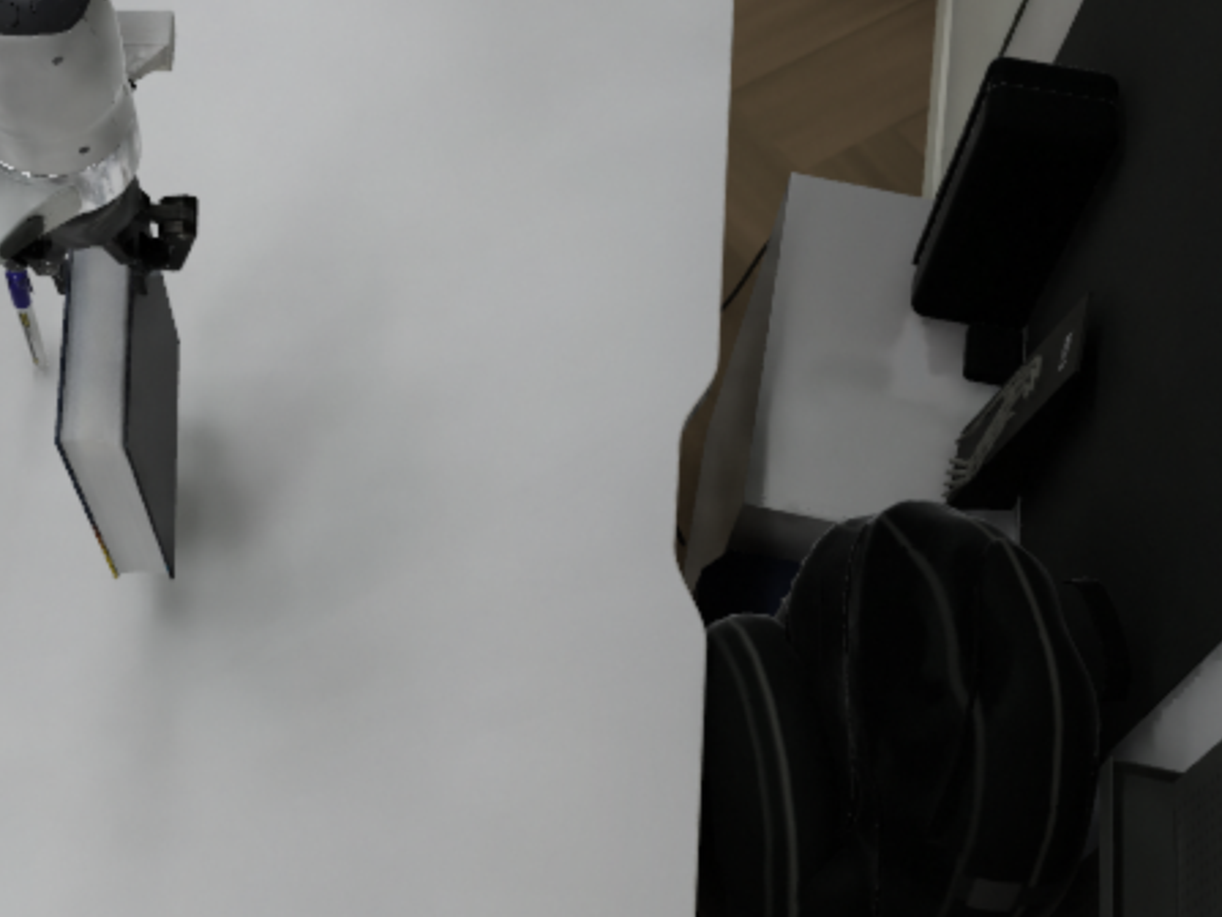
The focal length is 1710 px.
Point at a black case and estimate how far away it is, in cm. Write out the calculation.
Position in the image: (1032, 146)
Endpoints: (949, 168), (1079, 220)
Size in the image = sqrt((1079 - 949)**2 + (220 - 168)**2) = 140 px
Real size ~ 13.0 cm
Distance = focal length * real size / size in the image = 1710 * 13.0 / 140 = 158.8 cm
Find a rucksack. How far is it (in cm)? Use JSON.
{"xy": [953, 738], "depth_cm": 114.9}
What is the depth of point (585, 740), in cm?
131.2
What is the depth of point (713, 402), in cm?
234.9
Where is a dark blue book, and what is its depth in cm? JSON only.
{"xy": [113, 424], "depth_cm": 109.2}
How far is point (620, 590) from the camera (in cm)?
138.2
